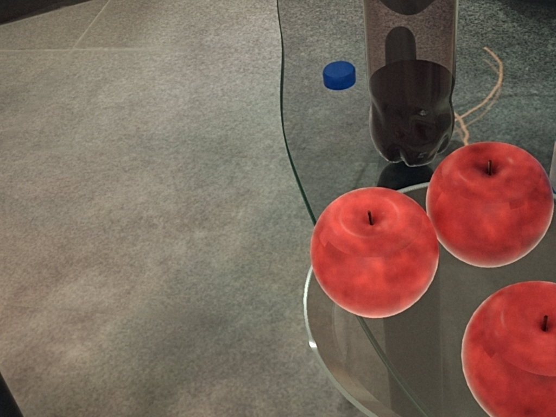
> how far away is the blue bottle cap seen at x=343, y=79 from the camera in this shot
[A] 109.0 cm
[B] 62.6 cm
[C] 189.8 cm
[B]
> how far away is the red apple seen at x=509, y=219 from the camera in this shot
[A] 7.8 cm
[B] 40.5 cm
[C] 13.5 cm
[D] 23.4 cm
[B]
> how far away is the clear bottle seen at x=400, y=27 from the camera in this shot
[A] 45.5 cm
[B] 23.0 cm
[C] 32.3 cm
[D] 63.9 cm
[A]
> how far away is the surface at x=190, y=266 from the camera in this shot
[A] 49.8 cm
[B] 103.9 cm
[B]
